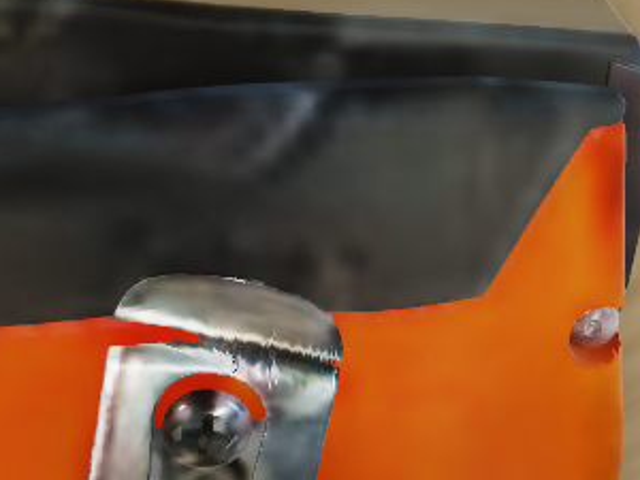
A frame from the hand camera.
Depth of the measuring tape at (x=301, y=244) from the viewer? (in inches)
6.0

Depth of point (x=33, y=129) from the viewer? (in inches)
5.9

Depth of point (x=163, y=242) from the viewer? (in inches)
6.0

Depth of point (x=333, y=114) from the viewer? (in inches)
5.9

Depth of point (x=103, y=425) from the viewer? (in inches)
6.1

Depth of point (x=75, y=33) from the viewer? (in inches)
5.9

